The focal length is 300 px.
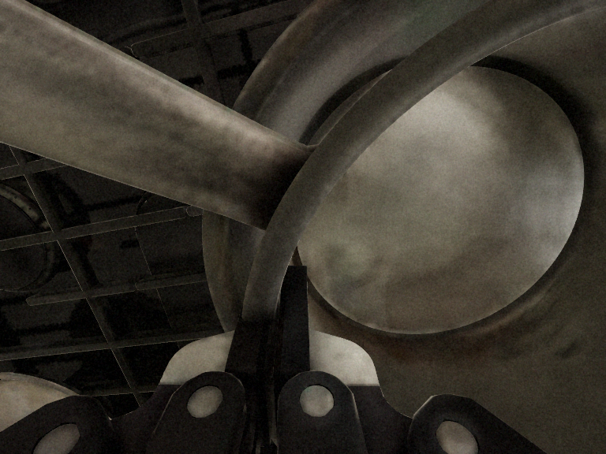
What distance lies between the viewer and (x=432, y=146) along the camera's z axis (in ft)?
0.418

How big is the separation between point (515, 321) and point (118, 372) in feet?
1.330

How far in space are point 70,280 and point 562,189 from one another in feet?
1.358

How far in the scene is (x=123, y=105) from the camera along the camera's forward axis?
0.050 meters

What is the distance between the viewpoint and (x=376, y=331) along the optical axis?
168mm

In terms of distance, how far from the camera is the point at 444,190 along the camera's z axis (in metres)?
0.135

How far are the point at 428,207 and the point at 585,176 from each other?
0.227 feet

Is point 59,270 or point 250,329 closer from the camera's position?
point 250,329

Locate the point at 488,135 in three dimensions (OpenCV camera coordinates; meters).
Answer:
(0.077, -0.038, 0.126)

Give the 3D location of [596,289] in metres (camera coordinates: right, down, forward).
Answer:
(0.130, 0.028, 0.134)

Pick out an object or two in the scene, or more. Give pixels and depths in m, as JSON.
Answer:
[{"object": "black stovetop", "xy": [137, 382], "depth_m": 0.276}]

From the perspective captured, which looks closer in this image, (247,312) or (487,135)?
(247,312)

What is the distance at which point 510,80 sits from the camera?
0.118m

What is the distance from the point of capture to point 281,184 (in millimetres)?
63

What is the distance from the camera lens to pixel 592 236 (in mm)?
139

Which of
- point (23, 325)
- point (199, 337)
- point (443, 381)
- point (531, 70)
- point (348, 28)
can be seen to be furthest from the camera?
point (23, 325)

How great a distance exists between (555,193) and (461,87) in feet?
0.222

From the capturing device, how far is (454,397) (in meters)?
0.046
